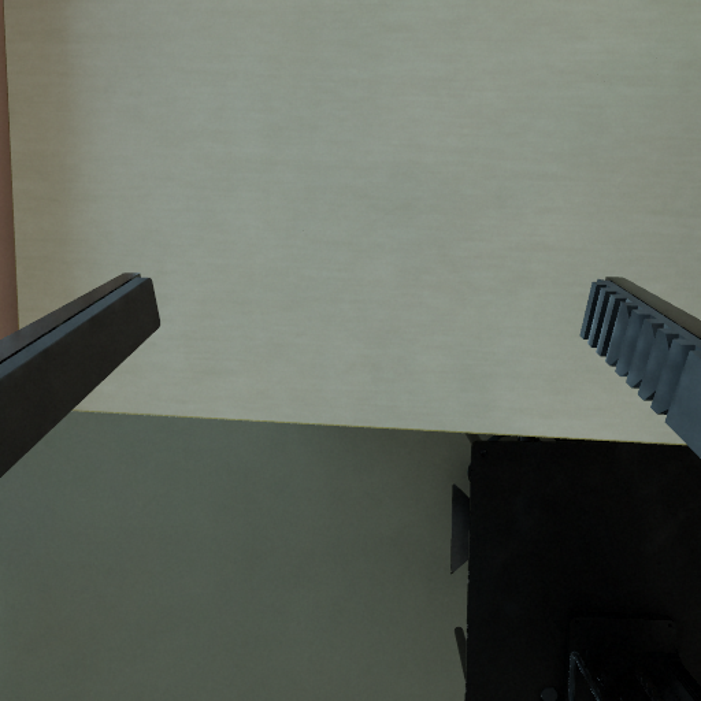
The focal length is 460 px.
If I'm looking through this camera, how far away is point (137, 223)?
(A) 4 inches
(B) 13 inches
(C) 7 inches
B
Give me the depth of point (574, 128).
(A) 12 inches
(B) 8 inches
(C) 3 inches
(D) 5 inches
A
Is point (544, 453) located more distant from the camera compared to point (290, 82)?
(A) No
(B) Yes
B
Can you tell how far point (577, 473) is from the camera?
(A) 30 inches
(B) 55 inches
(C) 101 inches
A
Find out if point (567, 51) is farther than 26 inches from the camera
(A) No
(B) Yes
A
